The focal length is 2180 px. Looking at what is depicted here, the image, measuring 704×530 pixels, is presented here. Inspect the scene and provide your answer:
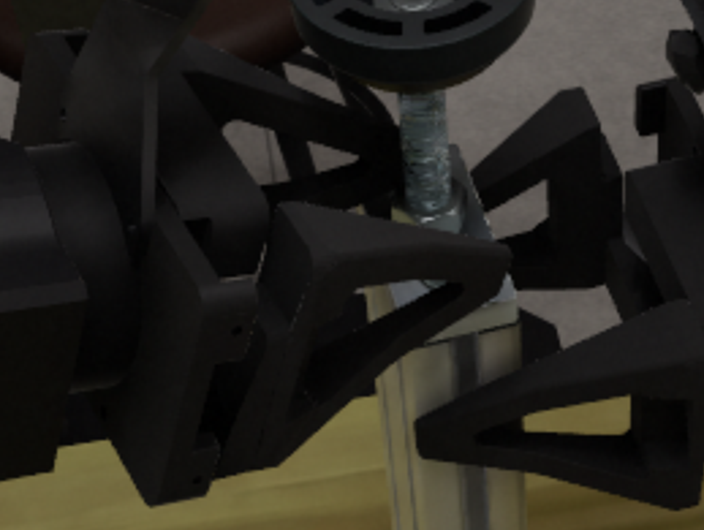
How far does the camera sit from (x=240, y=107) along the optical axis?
1.734 ft

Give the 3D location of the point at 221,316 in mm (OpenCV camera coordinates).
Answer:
(-27, 11, 459)

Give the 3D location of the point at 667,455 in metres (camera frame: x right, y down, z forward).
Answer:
(0.085, 0.051, 0.585)

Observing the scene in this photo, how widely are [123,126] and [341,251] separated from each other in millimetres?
54

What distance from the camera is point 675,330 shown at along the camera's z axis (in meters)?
0.556

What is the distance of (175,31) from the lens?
1.488ft

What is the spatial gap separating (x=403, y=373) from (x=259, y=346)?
100mm

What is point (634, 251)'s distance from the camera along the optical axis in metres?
0.640

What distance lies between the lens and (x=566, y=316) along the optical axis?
1.922 m

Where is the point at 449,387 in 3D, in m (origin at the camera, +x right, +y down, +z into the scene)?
(0.026, 0.032, 0.572)

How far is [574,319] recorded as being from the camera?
1.919 metres

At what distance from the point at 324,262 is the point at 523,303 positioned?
147.3 cm

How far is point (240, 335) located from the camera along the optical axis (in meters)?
0.465

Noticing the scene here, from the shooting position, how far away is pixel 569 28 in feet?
7.126

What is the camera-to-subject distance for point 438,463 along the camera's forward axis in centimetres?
59.4

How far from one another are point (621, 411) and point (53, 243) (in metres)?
0.491
